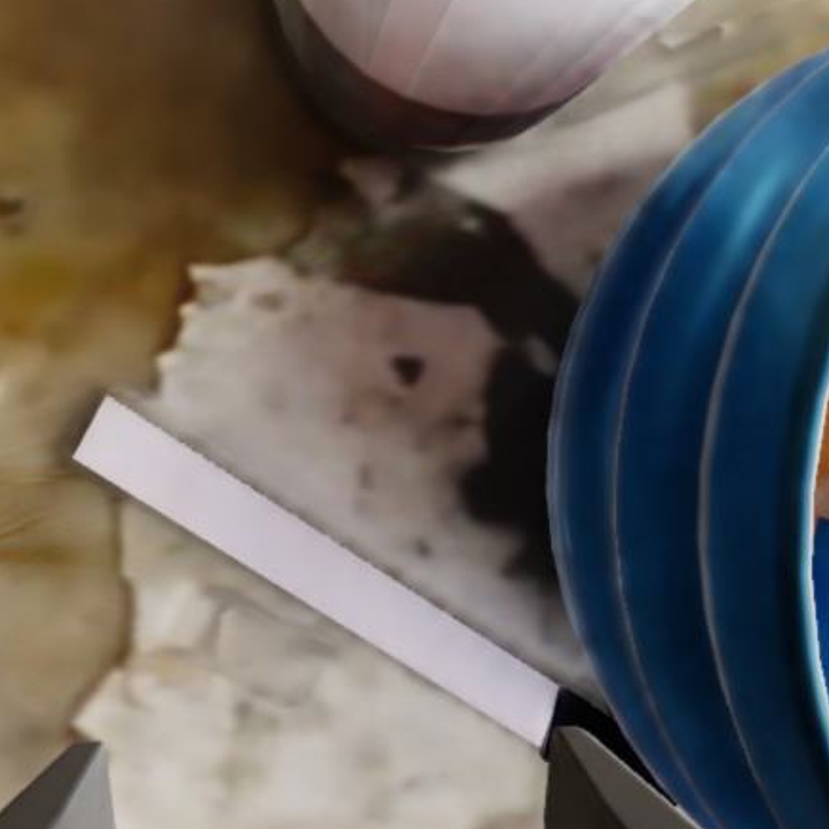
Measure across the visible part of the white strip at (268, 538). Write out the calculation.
Real size ≈ 14.3 cm
Edges: (89, 426), (551, 714)
Size in pixels = √((551 - 89)² + (714 - 426)²) = 544 px
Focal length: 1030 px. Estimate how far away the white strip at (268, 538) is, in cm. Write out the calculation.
Depth = focal length · real size / size in pixels = 1030 · 14.3 / 544 = 27.1 cm
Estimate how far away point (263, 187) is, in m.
0.268
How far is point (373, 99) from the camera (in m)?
0.235
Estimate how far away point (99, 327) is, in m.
0.265
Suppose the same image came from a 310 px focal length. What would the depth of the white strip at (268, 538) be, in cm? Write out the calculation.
Depth = focal length · real size / size in pixels = 310 · 14.3 / 544 = 8.1 cm
